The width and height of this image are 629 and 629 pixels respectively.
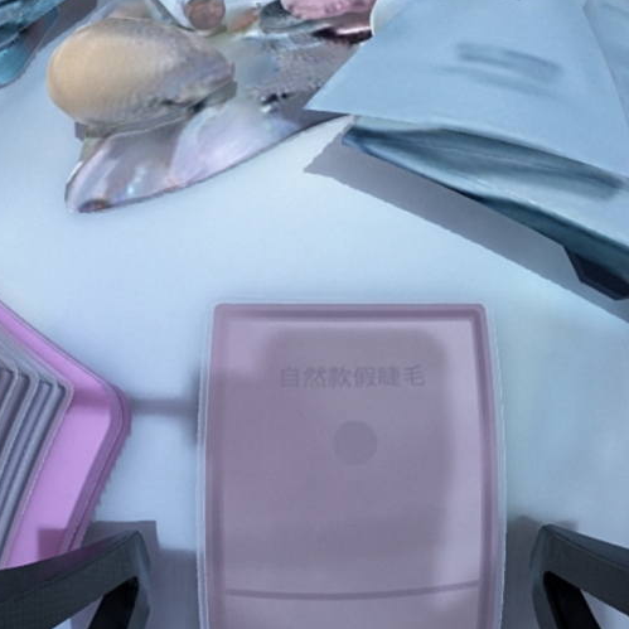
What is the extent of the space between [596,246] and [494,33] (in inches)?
2.75

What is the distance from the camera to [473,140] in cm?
9.3

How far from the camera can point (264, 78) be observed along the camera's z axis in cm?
12.8

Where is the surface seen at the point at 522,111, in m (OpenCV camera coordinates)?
(0.054, -0.052, 0.085)

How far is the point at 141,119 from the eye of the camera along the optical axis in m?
0.12

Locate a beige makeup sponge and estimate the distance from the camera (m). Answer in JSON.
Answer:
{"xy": [107, 52], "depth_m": 0.097}

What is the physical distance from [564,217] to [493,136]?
2.7 centimetres

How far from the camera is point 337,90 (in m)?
0.10

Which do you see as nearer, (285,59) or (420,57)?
(420,57)

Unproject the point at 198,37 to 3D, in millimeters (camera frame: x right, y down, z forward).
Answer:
(-40, -91, 108)

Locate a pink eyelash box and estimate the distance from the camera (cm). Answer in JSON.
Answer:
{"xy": [337, 517], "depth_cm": 8.3}

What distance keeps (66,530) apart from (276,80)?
157mm

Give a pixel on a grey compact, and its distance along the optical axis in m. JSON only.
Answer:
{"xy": [0, 20], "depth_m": 0.128}

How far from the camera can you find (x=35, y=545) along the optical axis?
0.257ft

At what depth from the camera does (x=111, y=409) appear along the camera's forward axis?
0.298 feet

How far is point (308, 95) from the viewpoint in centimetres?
12.7

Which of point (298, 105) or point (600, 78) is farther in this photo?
point (298, 105)

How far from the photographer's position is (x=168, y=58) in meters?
0.10
